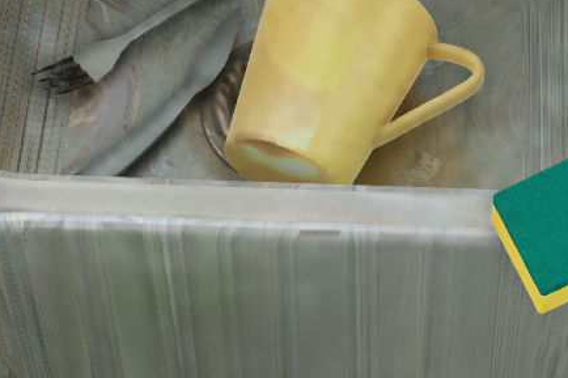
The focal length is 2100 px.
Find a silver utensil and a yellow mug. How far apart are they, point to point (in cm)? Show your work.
Silver utensil: pixel (94, 55), depth ≈ 130.7 cm
Yellow mug: pixel (327, 92), depth ≈ 120.5 cm
Gap in the image plane ≈ 15.0 cm
Depth gap = 130.7 - 120.5 = 10.2 cm
Distance = √(gap in the image plane² + depth gap²) = √(15.0² + 10.2²) = 18.1 cm
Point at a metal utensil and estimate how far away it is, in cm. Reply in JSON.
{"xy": [136, 140], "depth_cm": 127.1}
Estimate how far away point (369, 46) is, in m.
1.22
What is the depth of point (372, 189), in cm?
104.0
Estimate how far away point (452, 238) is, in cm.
102.6
